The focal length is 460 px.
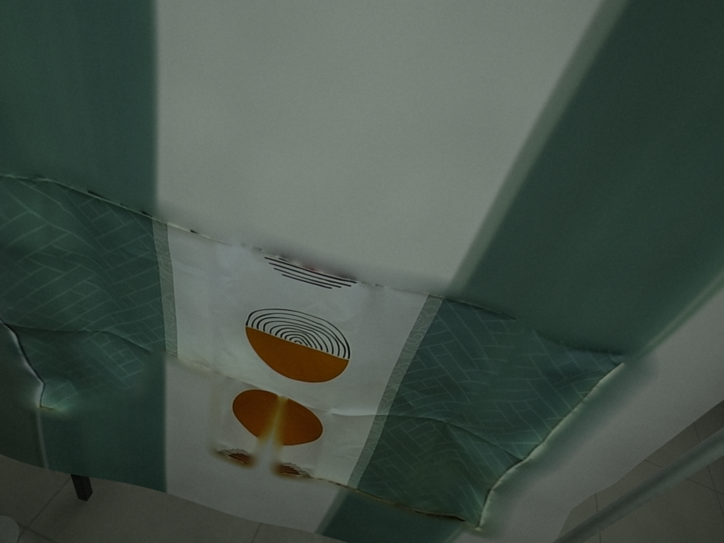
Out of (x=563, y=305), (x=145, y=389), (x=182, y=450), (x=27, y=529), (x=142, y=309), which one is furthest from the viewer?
(x=27, y=529)

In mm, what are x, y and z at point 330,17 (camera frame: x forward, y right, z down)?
(382, -26, -213)

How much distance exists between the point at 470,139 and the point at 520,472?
59.6cm

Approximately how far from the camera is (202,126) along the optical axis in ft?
1.515

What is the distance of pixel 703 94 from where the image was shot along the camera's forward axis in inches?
14.94

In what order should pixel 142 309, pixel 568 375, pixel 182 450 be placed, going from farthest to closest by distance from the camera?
pixel 182 450 → pixel 142 309 → pixel 568 375

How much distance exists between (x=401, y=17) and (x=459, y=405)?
0.546 metres

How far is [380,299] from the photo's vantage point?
564 millimetres

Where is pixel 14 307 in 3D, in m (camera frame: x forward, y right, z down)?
(0.683, -0.519, 0.054)

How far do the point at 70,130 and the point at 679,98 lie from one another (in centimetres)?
59.3

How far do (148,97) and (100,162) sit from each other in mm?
113

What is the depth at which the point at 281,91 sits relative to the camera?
426 millimetres

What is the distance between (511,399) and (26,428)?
95.0cm

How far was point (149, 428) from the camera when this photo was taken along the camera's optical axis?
87.3cm

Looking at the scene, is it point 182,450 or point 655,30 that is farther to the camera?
point 182,450

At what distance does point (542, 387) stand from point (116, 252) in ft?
1.953

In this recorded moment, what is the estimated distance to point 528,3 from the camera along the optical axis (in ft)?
1.180

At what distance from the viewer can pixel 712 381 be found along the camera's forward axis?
574 millimetres

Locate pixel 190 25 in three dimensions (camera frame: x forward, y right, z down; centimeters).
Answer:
(40.6, -15.3, -21.9)

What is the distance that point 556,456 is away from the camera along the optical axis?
2.356 ft

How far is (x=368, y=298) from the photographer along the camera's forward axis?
22.17 inches

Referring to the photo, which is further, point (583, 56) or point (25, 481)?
point (25, 481)
